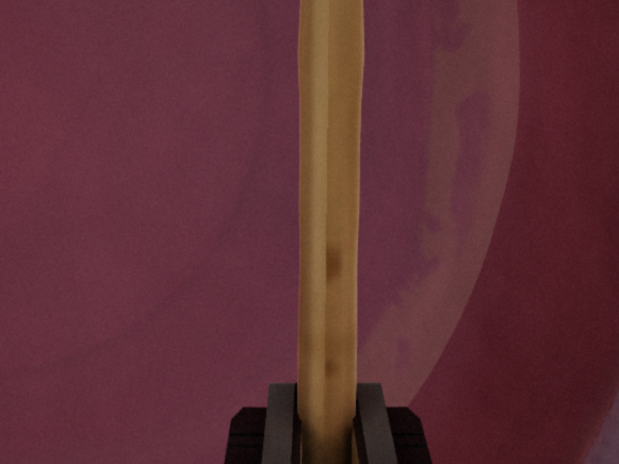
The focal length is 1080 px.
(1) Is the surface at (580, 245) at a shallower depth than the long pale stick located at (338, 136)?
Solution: no
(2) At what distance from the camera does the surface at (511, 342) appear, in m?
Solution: approx. 0.322 m
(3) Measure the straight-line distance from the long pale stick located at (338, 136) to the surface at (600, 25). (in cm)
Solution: approx. 12.7 cm
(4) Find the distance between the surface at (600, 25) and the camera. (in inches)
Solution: approx. 11.0 in
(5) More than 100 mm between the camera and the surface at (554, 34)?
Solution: yes
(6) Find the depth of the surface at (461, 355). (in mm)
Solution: approx. 345 mm
